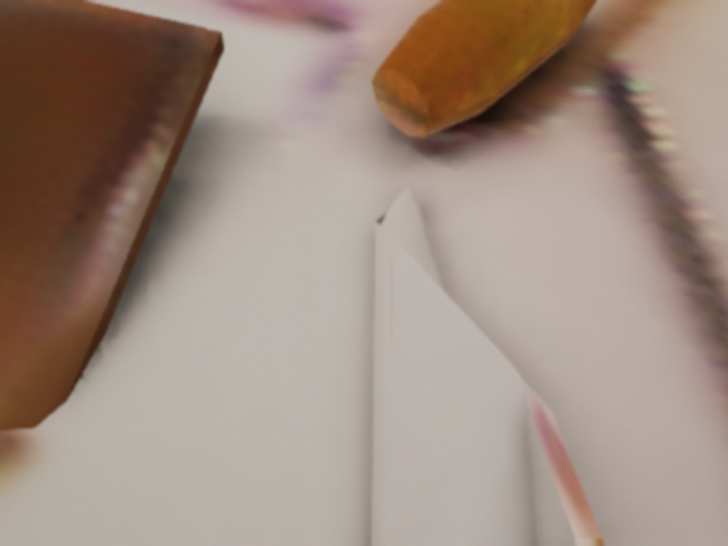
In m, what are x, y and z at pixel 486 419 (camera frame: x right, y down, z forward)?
(0.036, 0.043, 0.280)

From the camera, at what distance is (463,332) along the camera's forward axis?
298 mm

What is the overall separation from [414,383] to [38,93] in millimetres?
160

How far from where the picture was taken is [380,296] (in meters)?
0.32

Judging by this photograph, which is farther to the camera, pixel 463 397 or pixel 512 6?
pixel 512 6

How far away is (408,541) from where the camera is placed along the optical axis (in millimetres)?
268

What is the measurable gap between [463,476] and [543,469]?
30 mm

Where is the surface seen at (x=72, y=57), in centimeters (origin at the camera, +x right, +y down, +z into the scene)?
(-9.8, -7.3, 33.0)

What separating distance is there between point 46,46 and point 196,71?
0.05 metres

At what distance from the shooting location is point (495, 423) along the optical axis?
278 mm

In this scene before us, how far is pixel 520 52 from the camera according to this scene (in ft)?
1.14

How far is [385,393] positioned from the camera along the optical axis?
295 millimetres

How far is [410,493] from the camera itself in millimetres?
275

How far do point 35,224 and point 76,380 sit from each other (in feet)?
0.17

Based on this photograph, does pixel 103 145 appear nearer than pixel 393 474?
No

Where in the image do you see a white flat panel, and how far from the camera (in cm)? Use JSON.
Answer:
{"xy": [463, 404], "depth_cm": 28.5}

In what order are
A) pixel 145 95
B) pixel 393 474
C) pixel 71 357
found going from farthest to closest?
pixel 145 95
pixel 71 357
pixel 393 474

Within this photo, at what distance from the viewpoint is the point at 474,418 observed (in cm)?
28.1
